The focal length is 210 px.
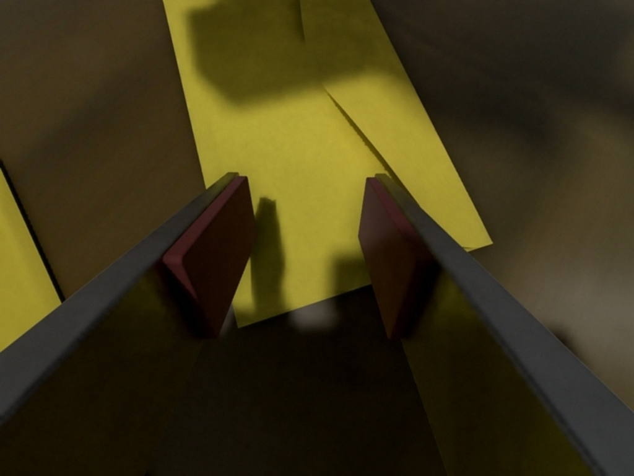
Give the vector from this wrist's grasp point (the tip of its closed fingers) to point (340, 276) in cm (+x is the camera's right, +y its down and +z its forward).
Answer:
(1.3, 2.6, 1.1)

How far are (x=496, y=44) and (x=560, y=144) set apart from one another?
0.065 m

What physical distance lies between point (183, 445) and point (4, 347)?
7.5 cm

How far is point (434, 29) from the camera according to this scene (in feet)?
0.393

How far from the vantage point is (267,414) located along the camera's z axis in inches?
3.13

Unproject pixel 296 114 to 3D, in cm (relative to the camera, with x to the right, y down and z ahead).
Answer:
(-0.9, -5.8, 10.1)

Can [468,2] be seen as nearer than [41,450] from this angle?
No

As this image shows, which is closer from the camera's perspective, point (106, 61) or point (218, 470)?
point (218, 470)

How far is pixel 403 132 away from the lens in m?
0.096

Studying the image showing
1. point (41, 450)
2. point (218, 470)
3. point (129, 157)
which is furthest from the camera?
point (129, 157)

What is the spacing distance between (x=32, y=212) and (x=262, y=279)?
108mm

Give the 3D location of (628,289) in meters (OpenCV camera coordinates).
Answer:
(0.132, 0.022, 0.091)

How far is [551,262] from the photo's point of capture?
9.3 centimetres

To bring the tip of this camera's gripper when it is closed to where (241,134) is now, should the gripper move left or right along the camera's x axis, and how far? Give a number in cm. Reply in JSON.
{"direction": "left", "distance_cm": 3.1}

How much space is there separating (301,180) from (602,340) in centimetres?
13.9

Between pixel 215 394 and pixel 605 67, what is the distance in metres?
0.247

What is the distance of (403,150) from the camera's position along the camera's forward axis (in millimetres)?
93

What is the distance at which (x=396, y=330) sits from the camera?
45mm

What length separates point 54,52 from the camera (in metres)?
0.113

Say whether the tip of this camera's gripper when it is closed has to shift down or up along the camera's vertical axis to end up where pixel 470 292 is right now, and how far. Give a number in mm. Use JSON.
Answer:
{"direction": "down", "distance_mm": 17}

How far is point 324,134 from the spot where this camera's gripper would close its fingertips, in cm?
4.5

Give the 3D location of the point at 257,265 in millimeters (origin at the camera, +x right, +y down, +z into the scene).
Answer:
(-24, 11, 86)

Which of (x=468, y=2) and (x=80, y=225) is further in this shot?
(x=468, y=2)

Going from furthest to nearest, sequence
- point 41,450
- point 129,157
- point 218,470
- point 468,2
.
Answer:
point 468,2 > point 129,157 > point 218,470 > point 41,450

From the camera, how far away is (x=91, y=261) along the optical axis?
0.091 meters

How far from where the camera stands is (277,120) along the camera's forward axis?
0.100 m
